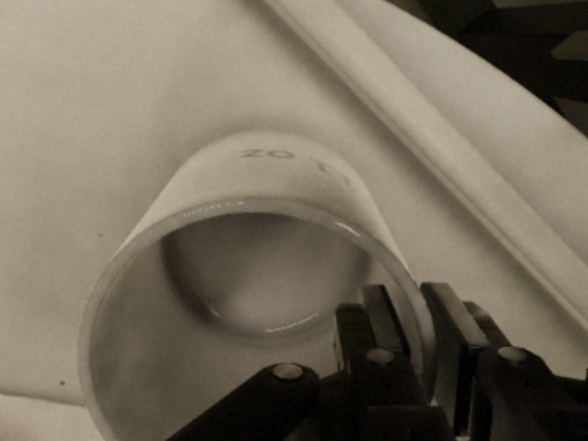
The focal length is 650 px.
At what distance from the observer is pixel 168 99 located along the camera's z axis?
221 millimetres

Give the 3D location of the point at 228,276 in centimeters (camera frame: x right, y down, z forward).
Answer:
(-2.4, 2.0, 23.3)

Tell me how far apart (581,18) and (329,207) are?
52.0 centimetres

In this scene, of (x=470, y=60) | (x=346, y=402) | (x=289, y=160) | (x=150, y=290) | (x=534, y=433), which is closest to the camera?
(x=534, y=433)

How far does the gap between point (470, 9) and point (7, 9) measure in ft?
2.474

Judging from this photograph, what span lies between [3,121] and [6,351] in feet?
0.294

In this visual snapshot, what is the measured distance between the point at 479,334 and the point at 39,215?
163 mm

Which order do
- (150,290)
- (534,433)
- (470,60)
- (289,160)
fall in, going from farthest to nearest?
1. (470,60)
2. (150,290)
3. (289,160)
4. (534,433)

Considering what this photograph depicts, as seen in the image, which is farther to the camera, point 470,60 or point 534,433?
point 470,60

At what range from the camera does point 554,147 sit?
0.238m

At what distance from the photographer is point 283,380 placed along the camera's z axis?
117 mm

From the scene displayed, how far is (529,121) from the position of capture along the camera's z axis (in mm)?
235

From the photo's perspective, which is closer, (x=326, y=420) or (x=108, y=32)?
(x=326, y=420)

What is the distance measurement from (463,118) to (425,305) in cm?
11.3

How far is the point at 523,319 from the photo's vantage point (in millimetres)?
251

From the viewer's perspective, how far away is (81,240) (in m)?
0.234

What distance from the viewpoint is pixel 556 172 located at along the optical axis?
0.241 m

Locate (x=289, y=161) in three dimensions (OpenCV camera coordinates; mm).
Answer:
(-1, -16, 172)

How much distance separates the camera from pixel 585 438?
95mm

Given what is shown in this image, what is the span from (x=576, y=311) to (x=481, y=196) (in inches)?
2.26

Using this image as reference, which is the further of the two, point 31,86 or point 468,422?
point 31,86

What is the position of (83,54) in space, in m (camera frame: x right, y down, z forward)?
(-0.071, -0.056, 0.216)

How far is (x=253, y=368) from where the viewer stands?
21.9 centimetres
